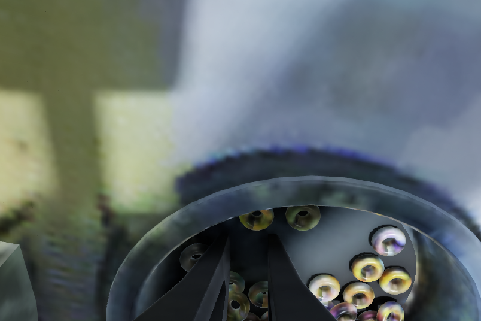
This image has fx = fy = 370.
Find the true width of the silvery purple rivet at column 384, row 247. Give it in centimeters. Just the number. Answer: 1.1
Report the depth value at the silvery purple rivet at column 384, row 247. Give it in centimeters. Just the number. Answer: 12.3
